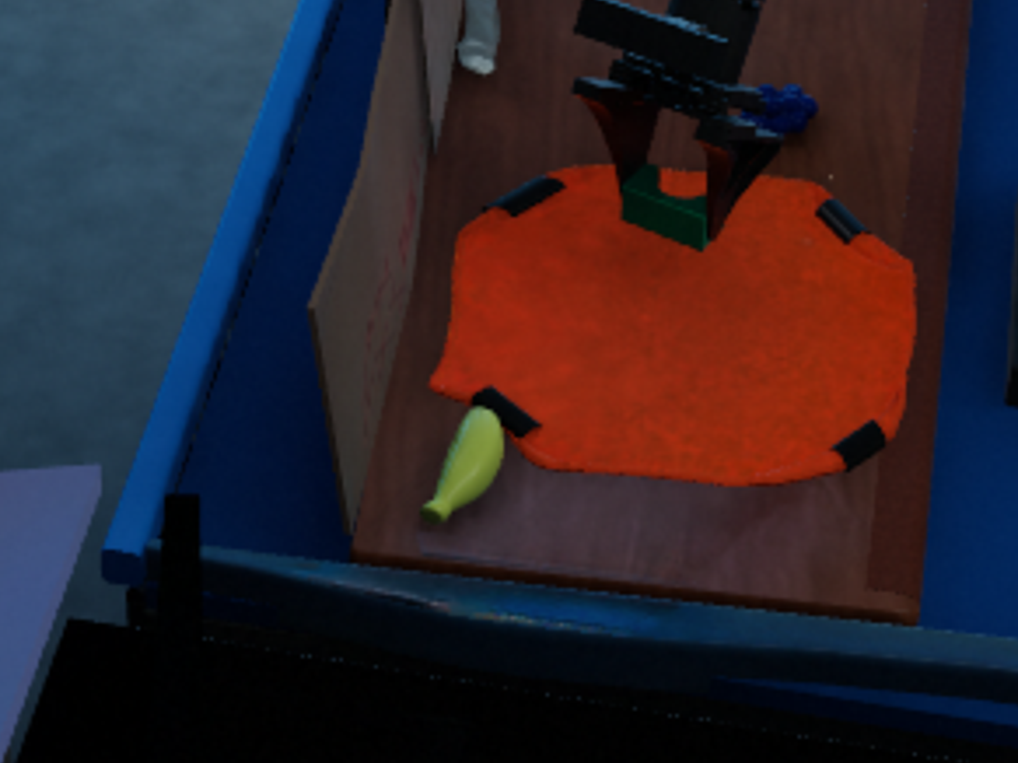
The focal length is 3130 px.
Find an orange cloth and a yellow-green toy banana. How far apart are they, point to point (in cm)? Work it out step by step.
Orange cloth: at (788, 323), depth: about 204.1 cm
Yellow-green toy banana: at (467, 453), depth: about 189.9 cm
Offset in the image plane: about 22.4 cm
Depth offset = 204.1 - 189.9 = 14.2 cm
Total distance = sqrt(offset in the image plane^2 + depth offset^2) = sqrt(22.4^2 + 14.2^2) = 26.5 cm
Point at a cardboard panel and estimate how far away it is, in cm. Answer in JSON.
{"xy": [376, 246], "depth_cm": 192.9}
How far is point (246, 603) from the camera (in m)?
1.878
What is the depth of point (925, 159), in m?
2.179
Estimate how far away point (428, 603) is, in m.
1.845
